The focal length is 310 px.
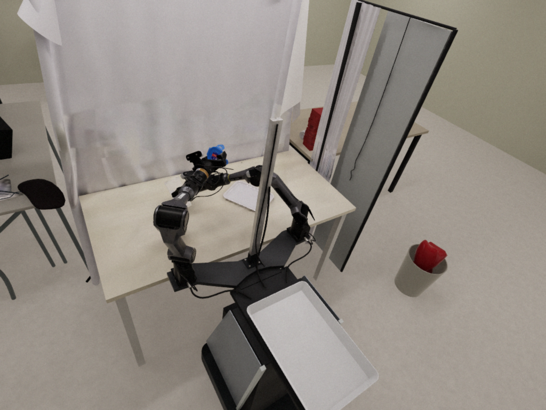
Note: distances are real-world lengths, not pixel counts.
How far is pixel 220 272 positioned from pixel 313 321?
44.0 cm

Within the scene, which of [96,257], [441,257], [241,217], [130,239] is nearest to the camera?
[96,257]

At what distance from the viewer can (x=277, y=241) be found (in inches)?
60.98

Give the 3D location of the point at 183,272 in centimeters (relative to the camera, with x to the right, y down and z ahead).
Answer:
(-34.7, 26.2, 121.4)

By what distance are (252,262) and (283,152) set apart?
1.059 meters

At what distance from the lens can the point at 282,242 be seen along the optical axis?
1.546m

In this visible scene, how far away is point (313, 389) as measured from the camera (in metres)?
1.070

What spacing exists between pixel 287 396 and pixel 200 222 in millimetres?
1013

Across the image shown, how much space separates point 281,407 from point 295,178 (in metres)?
1.280

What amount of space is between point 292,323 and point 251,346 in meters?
0.183

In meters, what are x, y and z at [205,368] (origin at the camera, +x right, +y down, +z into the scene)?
(-0.377, 0.910, 1.742)

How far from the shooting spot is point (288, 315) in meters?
1.269

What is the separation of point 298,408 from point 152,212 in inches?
43.95

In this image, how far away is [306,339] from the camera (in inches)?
47.30

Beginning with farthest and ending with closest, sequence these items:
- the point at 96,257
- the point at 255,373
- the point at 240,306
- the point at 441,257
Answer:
the point at 441,257 > the point at 96,257 > the point at 240,306 > the point at 255,373

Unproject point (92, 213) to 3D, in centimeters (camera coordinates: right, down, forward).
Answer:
(-90.1, 4.1, 155.7)

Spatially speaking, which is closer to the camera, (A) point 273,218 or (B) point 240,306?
(B) point 240,306

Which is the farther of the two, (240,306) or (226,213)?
(226,213)

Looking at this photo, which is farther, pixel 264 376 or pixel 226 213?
pixel 226 213

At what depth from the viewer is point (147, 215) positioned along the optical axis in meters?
1.596

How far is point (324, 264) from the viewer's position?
2245 mm

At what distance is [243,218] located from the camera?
168.4 centimetres

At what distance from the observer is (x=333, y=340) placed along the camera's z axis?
1.215 metres
